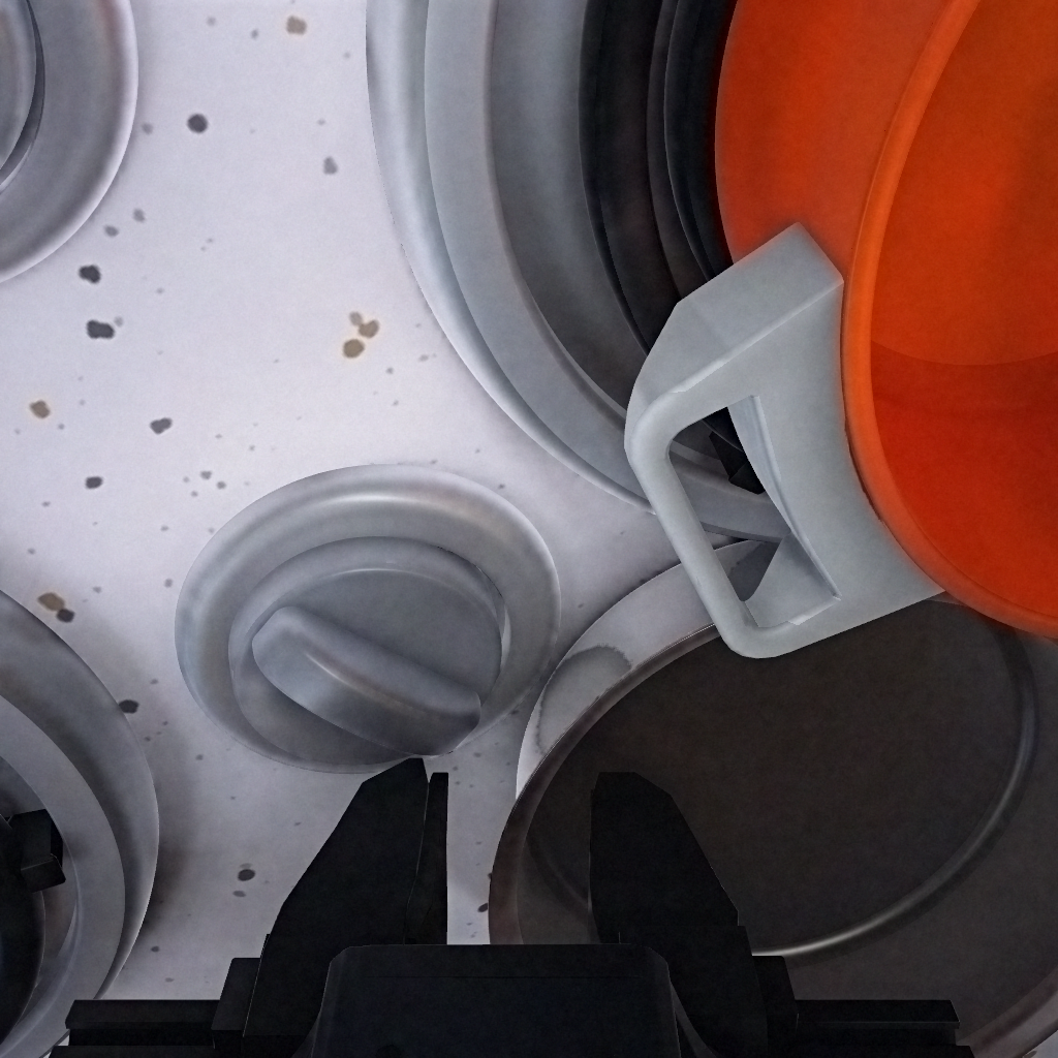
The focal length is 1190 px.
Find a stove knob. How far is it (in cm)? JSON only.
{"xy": [350, 678], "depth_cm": 15.1}
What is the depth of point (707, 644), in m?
0.182
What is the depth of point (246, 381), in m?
0.145
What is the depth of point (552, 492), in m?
0.165
